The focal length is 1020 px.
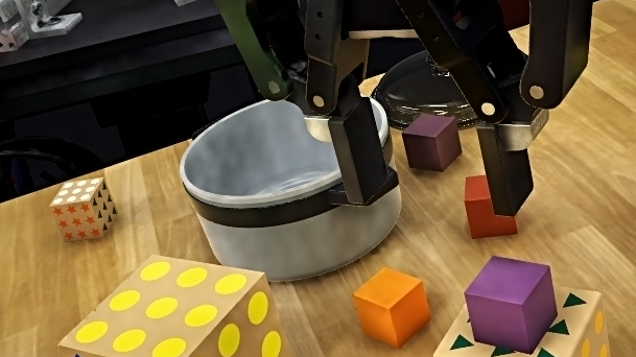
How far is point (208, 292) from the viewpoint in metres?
0.46

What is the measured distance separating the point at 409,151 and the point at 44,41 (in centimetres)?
39.2

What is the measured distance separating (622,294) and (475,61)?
216 mm

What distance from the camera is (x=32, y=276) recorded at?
654mm

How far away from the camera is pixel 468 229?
579 mm

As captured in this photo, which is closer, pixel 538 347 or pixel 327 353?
pixel 538 347

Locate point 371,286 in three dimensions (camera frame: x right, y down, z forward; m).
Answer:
(0.027, 0.054, 0.510)

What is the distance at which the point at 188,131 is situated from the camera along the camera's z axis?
0.93 metres

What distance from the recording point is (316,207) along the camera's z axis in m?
0.55

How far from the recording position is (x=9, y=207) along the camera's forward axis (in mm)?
748

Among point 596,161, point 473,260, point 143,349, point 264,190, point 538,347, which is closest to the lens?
point 538,347

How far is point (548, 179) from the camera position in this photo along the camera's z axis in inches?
23.74

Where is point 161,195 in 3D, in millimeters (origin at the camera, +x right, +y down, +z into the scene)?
(-108, 12, 705)

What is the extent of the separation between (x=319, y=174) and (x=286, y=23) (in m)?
0.28

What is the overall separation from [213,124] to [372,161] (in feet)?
0.83

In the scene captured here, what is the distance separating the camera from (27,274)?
658mm

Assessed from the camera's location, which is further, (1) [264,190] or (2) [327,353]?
(1) [264,190]
